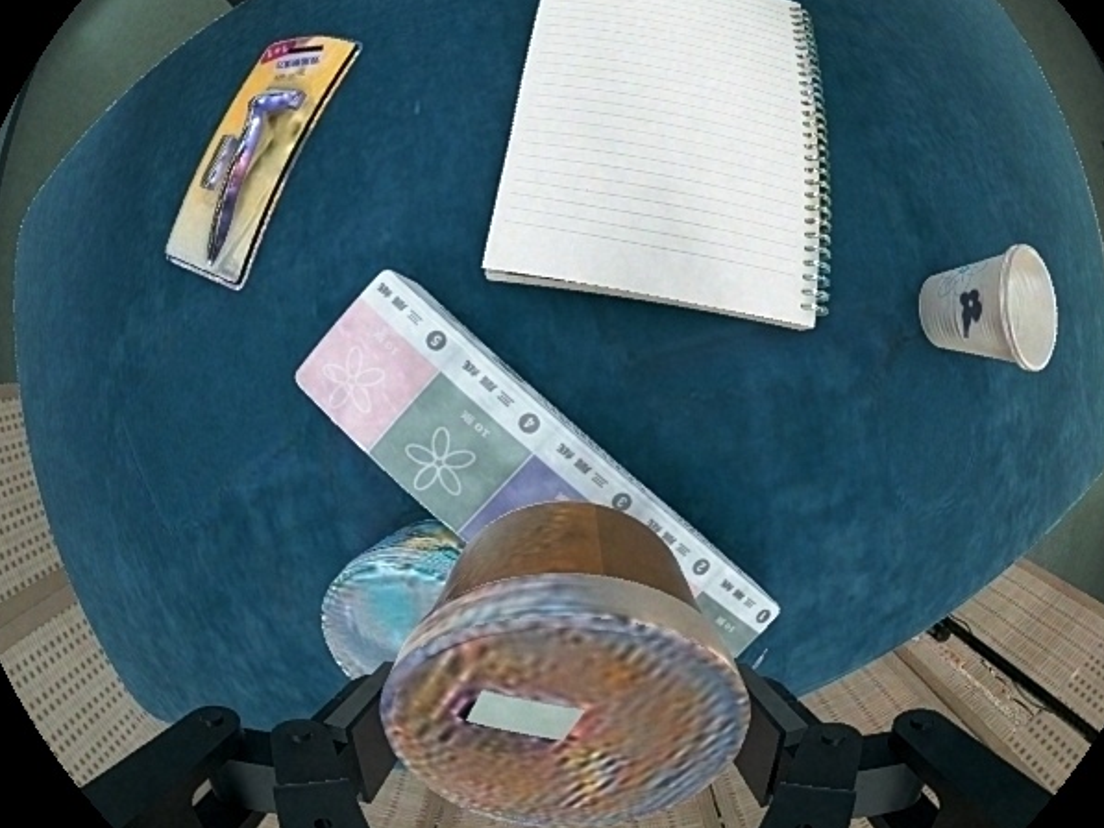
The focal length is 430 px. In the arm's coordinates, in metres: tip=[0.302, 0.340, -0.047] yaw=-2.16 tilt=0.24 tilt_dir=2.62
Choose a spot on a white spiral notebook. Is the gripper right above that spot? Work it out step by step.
White spiral notebook: at (625, 111)
Going straight down, the gripper lands at: (564, 621)
Error right in the image ~ 0.035 m
Error up in the image ~ 0.228 m
Image right, in the arm's axes = (cos(yaw), sin(yaw)) = (cos(-2.16), sin(-2.16)) = (-0.556, -0.831)
Image up, in the arm's axes = (-sin(yaw), cos(yaw)) = (0.831, -0.556)
Move = error right * image right + error up * image up = 0.035 * (-0.556, -0.831) + 0.228 * (0.831, -0.556) = (0.170, -0.156) m
Goal = tip + move = (0.302, 0.340) + (0.170, -0.156) = (0.472, 0.184) m
Distance to move = sqrt(0.170**2 + (-0.156)**2) = 0.231 m
Lined up (within 0.02 m)? 0.231 >= 0.02, so no
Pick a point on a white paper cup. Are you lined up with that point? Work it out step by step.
White paper cup: at (956, 307)
Going straight down, the gripper lands at: (564, 621)
Error right in the image ~ 0.236 m
Error up in the image ~ 0.127 m
Image right, in the arm's axes = (cos(yaw), sin(yaw)) = (cos(-2.16), sin(-2.16)) = (-0.556, -0.831)
Image up, in the arm's axes = (-sin(yaw), cos(yaw)) = (0.831, -0.556)
Move = error right * image right + error up * image up = 0.236 * (-0.556, -0.831) + 0.127 * (0.831, -0.556) = (-0.026, -0.267) m
Goal = tip + move = (0.302, 0.340) + (-0.026, -0.267) = (0.276, 0.073) m
Distance to move = sqrt((-0.026)**2 + (-0.267)**2) = 0.268 m
Lined up (within 0.02 m)? 0.268 >= 0.02, so no
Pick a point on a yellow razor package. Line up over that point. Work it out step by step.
Yellow razor package: at (219, 244)
Going straight down, the gripper lands at: (564, 621)
Error right in the image ~ -0.221 m
Error up in the image ~ 0.169 m
Image right, in the arm's axes = (cos(yaw), sin(yaw)) = (cos(-2.16), sin(-2.16)) = (-0.556, -0.831)
Image up, in the arm's axes = (-sin(yaw), cos(yaw)) = (0.831, -0.556)
Move = error right * image right + error up * image up = -0.221 * (-0.556, -0.831) + 0.169 * (0.831, -0.556) = (0.263, 0.090) m
Goal = tip + move = (0.302, 0.340) + (0.263, 0.090) = (0.565, 0.430) m
Distance to move = sqrt(0.263**2 + 0.090**2) = 0.278 m
Already lined up (within 0.02 m)? 0.278 >= 0.02, so no
